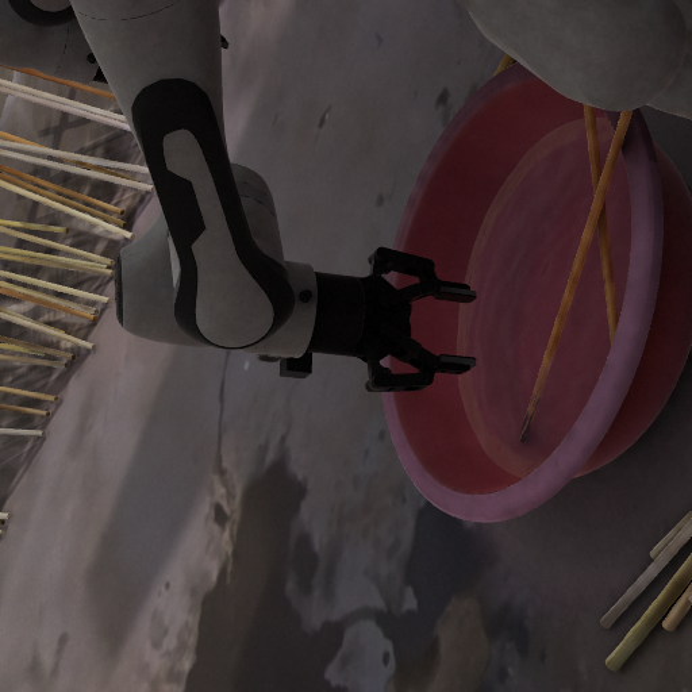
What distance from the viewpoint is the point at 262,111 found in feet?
8.93

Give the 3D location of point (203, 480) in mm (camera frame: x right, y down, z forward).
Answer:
(-236, 223, 2683)

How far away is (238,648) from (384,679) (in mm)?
456

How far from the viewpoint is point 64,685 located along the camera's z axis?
10.262 feet

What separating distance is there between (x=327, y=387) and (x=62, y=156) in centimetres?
123.3

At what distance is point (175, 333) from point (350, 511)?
816 millimetres

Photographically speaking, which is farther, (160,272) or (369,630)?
(369,630)

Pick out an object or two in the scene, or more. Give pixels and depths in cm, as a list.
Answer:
- bamboo stick [562, 311]: 168.3 cm
- long pale stick [611, 312]: 163.2 cm

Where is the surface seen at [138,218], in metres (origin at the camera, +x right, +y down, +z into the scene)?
(-0.410, -0.252, 3.200)

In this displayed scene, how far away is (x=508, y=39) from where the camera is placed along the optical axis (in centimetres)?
120.8

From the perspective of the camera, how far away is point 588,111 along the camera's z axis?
1599 millimetres

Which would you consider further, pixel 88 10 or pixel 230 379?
pixel 230 379

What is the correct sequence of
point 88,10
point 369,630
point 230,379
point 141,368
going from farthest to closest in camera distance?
point 141,368 > point 230,379 > point 369,630 > point 88,10

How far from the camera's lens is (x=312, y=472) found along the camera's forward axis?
232.7 centimetres

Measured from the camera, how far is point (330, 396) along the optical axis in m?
2.32

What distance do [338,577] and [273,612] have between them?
20.1 centimetres

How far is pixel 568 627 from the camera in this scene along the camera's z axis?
1.73 m

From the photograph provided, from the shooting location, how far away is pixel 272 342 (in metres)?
1.46
